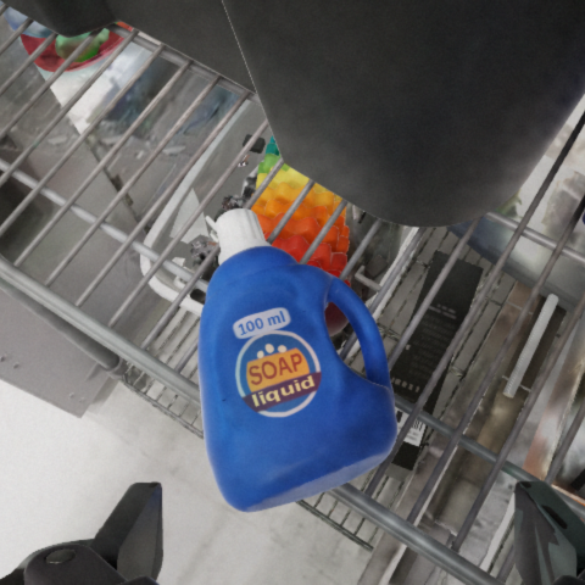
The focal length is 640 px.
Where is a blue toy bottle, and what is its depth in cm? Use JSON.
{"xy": [251, 372], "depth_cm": 23.6}
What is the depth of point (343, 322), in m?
0.72
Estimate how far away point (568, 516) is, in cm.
13.4
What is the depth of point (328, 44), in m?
0.20
